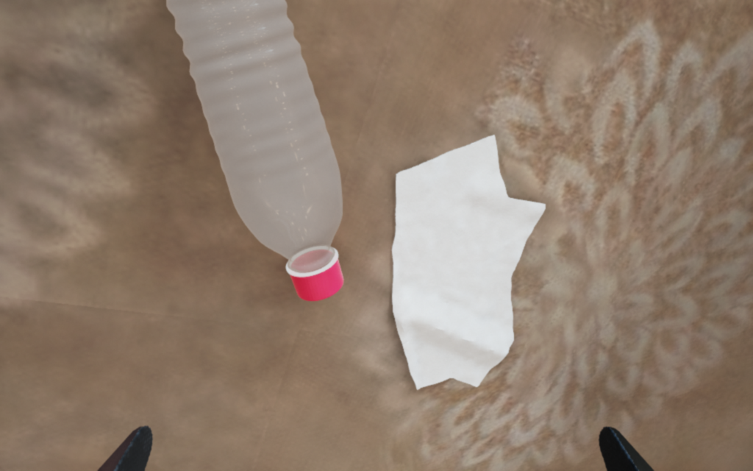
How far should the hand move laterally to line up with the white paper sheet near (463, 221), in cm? right: 6.4 centimetres
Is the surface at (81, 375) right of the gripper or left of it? left
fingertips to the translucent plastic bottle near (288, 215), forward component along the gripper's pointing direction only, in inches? 4.9 inches
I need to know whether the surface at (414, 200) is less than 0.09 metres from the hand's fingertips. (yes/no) no
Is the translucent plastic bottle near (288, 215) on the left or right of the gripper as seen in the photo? left
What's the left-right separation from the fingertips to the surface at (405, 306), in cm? right: 2.2 centimetres
